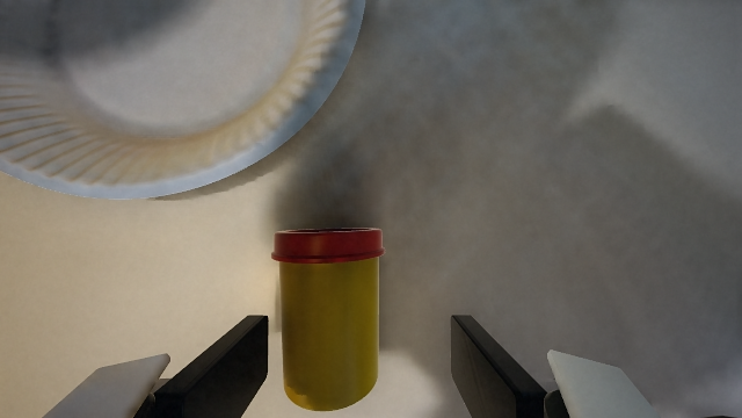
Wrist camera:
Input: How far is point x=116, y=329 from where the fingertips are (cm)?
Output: approximately 12.3 centimetres
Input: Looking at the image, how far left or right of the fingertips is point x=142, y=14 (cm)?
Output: left: 12.8 centimetres
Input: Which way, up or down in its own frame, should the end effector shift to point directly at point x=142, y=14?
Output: up
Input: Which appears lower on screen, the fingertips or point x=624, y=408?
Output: point x=624, y=408
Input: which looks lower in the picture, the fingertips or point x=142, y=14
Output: the fingertips
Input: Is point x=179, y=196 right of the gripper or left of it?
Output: left
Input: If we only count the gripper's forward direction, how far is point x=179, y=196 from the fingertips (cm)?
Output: approximately 3.2 centimetres
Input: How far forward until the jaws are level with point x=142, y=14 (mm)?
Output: approximately 41 millimetres
